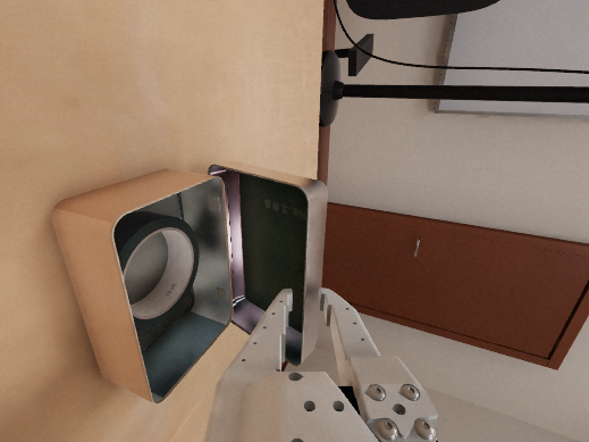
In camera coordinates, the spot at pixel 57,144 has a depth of 4.8 inches.
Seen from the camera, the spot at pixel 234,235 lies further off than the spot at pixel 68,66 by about 3.4 inches.
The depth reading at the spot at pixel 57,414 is 5.7 inches.
